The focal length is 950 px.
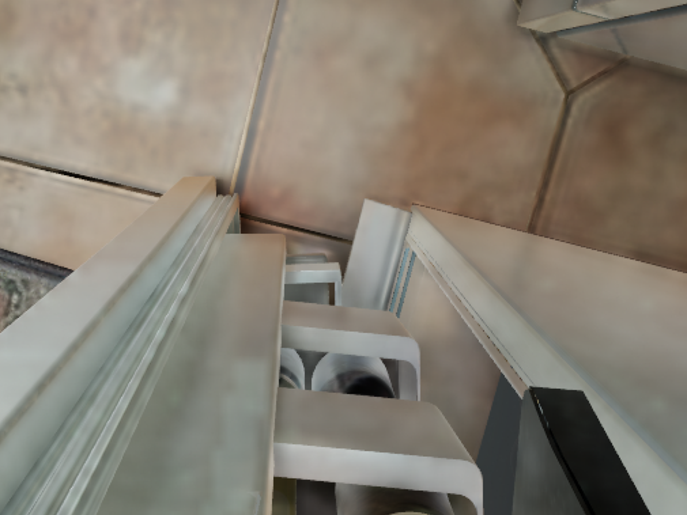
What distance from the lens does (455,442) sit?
0.474m

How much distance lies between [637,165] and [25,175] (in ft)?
2.338

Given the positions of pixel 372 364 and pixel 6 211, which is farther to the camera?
pixel 6 211

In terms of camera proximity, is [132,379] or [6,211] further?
[6,211]

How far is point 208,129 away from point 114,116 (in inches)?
4.28

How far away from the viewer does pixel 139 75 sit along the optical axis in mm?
1080

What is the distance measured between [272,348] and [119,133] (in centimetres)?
59.9

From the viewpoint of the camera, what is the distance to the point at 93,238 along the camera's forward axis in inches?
43.81

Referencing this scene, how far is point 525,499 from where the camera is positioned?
11.1cm

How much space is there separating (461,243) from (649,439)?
0.469 metres

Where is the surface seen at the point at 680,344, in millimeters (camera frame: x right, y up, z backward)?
(212, -55, -608)

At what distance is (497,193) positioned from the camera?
112.3 cm

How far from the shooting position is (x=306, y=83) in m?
1.090

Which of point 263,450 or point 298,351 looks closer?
point 263,450

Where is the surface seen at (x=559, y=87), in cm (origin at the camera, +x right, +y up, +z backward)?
(24.8, 19.5, -110.3)

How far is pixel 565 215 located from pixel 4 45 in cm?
67.5

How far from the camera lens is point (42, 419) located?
316 mm

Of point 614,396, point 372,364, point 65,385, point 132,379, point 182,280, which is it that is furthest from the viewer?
point 372,364

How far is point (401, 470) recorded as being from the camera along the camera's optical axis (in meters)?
0.446

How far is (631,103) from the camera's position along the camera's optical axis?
1.110 meters

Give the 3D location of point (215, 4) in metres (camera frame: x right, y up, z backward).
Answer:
(-0.144, 0.285, -1.070)

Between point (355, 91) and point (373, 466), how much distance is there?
27.95 inches

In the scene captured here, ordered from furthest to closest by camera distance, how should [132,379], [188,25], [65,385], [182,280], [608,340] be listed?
[188,25] → [182,280] → [608,340] → [132,379] → [65,385]
